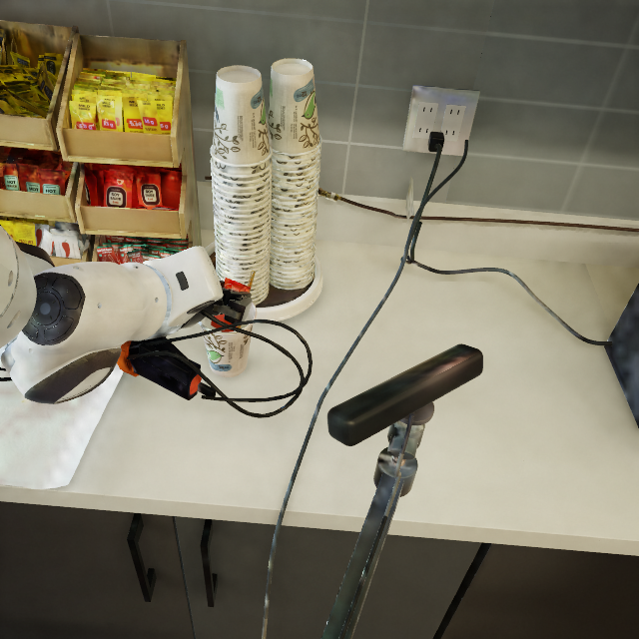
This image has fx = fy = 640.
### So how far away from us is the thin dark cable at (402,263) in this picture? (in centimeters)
95.3

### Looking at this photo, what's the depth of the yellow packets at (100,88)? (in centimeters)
92.8

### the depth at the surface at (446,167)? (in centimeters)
115.9

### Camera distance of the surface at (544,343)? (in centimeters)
110.0

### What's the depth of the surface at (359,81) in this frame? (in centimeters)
105.9

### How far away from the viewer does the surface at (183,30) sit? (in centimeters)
101.7

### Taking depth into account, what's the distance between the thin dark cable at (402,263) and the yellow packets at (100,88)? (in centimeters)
50.9

